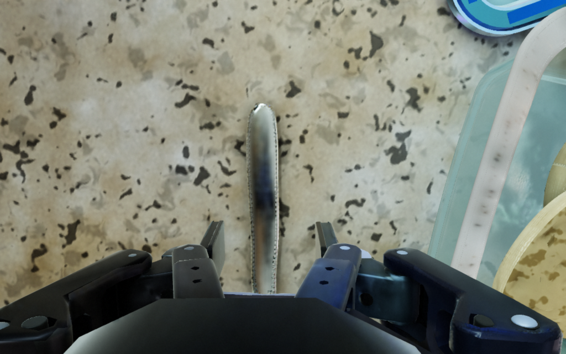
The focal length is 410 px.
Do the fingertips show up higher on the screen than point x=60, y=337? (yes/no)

Yes.

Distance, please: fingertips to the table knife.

1.3 in.

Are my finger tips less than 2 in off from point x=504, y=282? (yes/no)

No.

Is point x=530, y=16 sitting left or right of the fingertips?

Right.

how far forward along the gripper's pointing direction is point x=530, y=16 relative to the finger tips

0.9 in.

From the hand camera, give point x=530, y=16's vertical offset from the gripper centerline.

Up: 4.2 in.

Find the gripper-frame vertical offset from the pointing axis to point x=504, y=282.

Down: 0.8 in.

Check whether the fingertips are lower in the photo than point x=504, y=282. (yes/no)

No.

